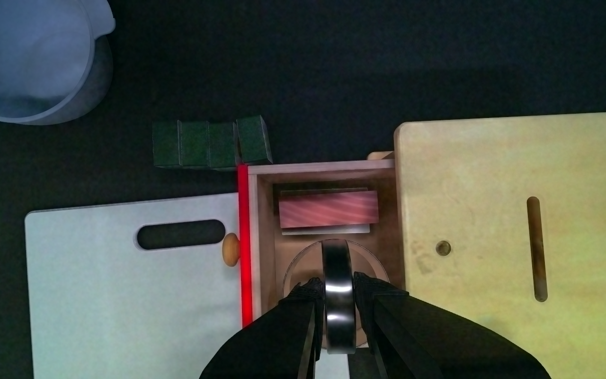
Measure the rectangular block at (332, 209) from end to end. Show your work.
Physical size ≈ 7.5 cm
Edge pixels: (279, 213), (378, 206)
Size in pixels = √((378 - 279)² + (213 - 206)²) = 99 px
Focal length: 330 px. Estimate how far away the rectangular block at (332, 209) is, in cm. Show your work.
Depth = focal length · physical size / size in pixels = 330 · 7.5 / 99 = 25.0 cm
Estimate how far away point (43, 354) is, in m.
0.291
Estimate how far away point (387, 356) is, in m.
0.106
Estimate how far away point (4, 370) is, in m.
0.297
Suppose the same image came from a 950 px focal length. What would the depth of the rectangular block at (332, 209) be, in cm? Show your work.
Depth = focal length · physical size / size in pixels = 950 · 7.5 / 99 = 72.0 cm
